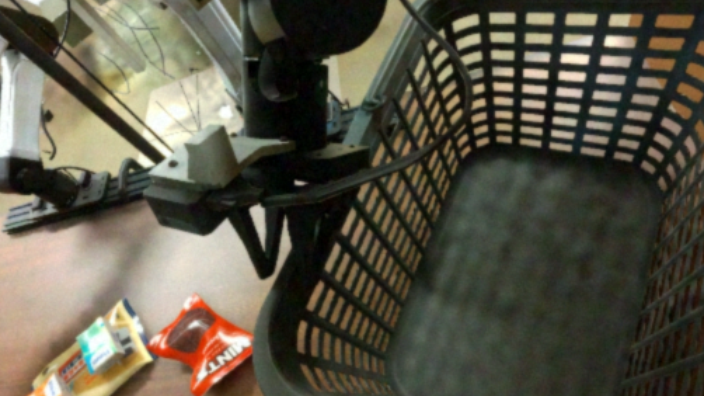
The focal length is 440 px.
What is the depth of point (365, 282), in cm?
44.7
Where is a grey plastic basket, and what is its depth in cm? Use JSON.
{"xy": [498, 368], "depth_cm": 48.6}
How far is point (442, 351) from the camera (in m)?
0.515
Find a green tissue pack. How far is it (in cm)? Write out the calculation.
Pixel: (94, 347)
Endpoints: (89, 327), (110, 367)
Size in the image = sqrt((110 - 89)**2 + (367 - 327)**2) = 45 px
True size ~ 7.3 cm
Depth = focal length * true size / size in the image = 440 * 7.3 / 45 = 71.4 cm
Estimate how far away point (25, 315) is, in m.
0.848
